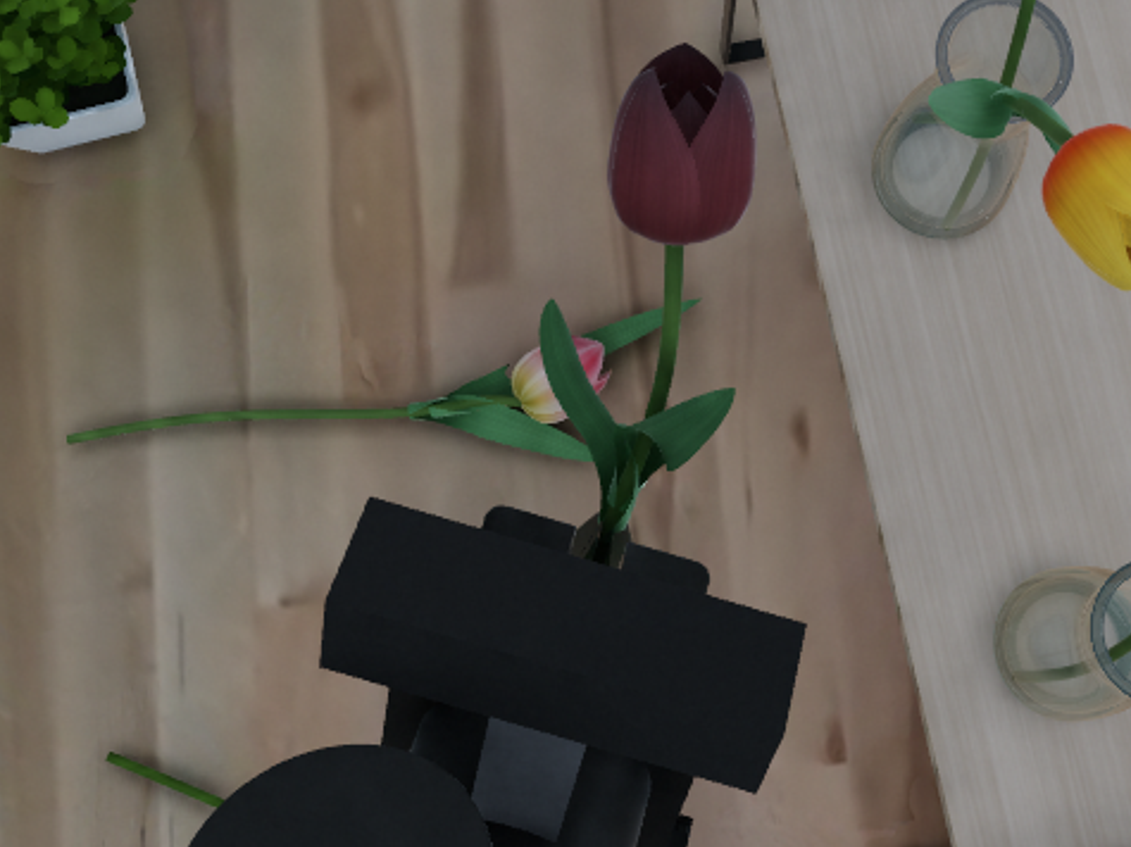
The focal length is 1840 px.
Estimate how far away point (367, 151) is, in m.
0.904
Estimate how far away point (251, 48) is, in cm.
91.4
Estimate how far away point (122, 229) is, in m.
0.889
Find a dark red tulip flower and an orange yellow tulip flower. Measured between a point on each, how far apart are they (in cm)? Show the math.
Dark red tulip flower: at (653, 174), depth: about 42.5 cm
Orange yellow tulip flower: at (1096, 167), depth: about 46.2 cm
Gap in the image plane: about 11.0 cm
Depth gap = 46.2 - 42.5 = 3.7 cm
Total distance = sqrt(gap in the image plane^2 + depth gap^2) = sqrt(11.0^2 + 3.7^2) = 11.6 cm
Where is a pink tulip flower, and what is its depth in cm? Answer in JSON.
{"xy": [532, 431], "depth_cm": 86.6}
